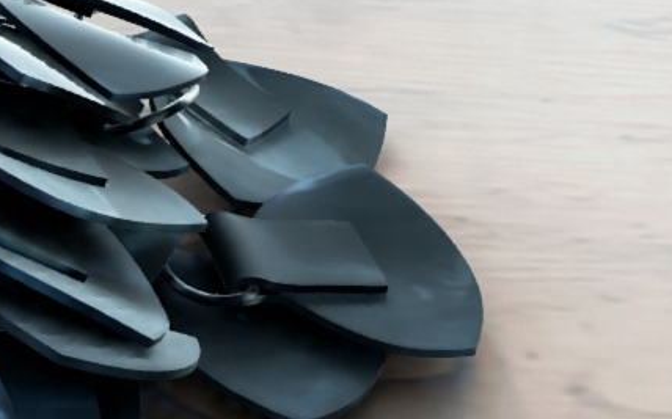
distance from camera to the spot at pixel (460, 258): 55.0 cm
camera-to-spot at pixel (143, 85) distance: 53.4 cm
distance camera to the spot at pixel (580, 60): 63.2 cm
